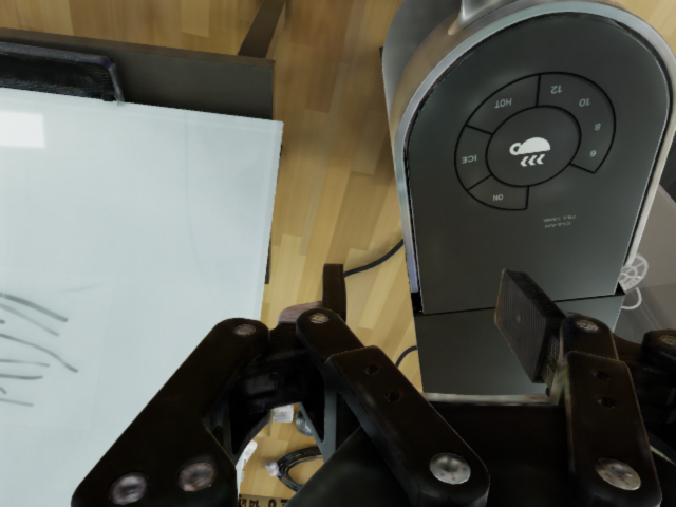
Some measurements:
Q1. Compared to point 32,468, how much farther from the lens is point 264,457 in millimetres? Tell me briefly.
A1. by 849mm

Q2. please estimate depth for the coiled black cable at 270,468
(Unit: millimetres) Tell me briefly.
A2. Close to 1107mm.

Q3. What's the additional depth of point 20,430 compared with point 675,379 in millimetres? Tell me briefly.
A3. 158mm, approximately.

Q4. Work out which of point 280,431 and point 633,473 is closer to the camera. Answer in a sentence.
A4. Point 633,473 is closest.

Q5. point 283,288 further than 390mm from cam
Return a boolean.
A5. True

